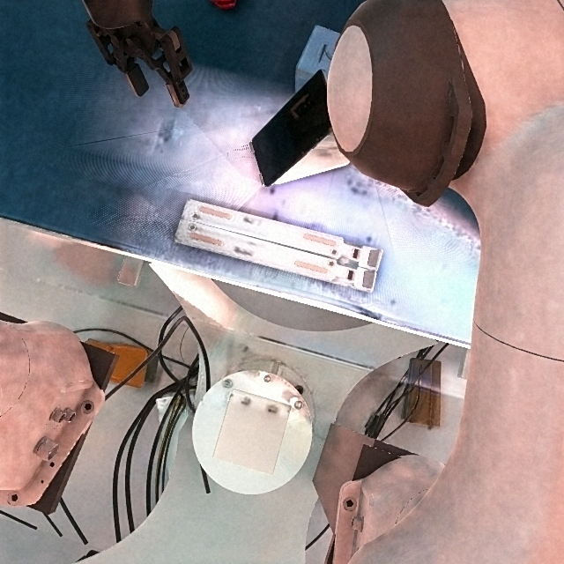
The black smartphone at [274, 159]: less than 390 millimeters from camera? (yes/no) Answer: no
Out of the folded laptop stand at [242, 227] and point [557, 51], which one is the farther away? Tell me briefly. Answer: The folded laptop stand at [242, 227], by depth.
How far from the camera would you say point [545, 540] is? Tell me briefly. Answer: 263 millimeters.
